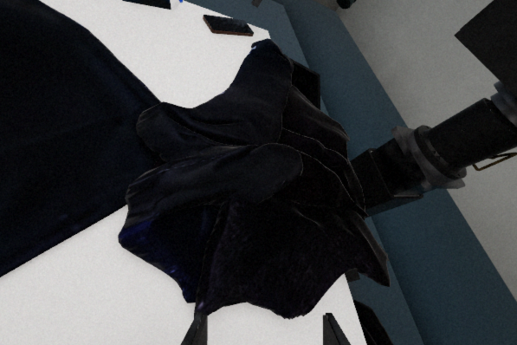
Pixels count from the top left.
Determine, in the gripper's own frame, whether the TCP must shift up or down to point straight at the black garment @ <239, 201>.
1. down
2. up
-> 2. up
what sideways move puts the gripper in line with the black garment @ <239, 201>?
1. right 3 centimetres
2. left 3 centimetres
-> 2. left 3 centimetres
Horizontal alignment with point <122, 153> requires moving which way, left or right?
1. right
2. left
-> 2. left
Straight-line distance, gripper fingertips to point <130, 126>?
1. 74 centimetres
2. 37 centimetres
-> 2. 37 centimetres
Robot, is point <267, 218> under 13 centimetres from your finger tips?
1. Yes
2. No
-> 2. No
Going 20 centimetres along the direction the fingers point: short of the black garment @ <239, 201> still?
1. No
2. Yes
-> 1. No
